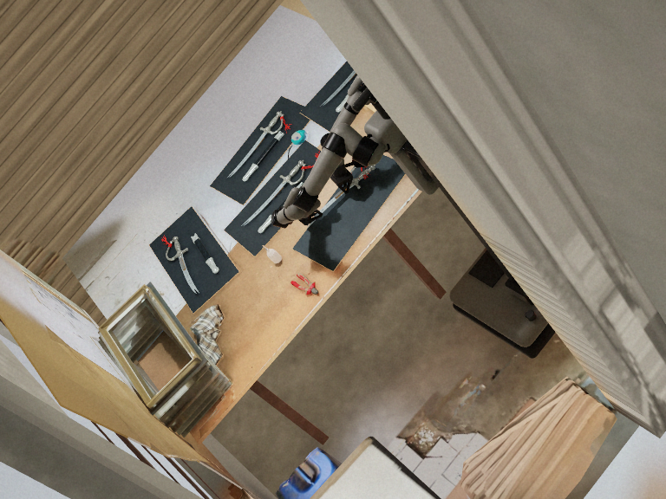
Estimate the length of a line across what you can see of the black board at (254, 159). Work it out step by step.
True size ≈ 52.0 cm
Endpoints: (226, 195), (299, 104)
Size in the image = sqrt((299 - 226)^2 + (195 - 104)^2) = 117 px
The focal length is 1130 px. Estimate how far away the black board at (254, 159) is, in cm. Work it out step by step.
Distance = focal length * true size / size in the image = 1130 * 52.0 / 117 = 502.2 cm
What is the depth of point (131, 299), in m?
4.56
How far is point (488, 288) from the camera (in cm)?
483.6
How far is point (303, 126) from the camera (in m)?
4.90
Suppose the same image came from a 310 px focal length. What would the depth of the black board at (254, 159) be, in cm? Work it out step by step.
Distance = focal length * true size / size in the image = 310 * 52.0 / 117 = 137.8 cm
